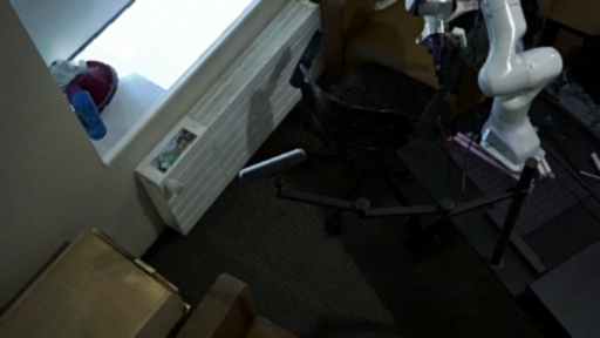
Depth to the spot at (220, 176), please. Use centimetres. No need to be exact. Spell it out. three hundred seven centimetres
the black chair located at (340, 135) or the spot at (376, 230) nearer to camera the black chair located at (340, 135)
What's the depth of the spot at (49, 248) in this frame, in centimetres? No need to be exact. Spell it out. two hundred fifty-two centimetres
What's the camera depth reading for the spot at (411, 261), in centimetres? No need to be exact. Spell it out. three hundred eight centimetres
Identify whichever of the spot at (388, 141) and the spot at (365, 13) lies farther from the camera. the spot at (365, 13)
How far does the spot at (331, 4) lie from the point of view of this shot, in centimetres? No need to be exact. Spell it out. three hundred one centimetres
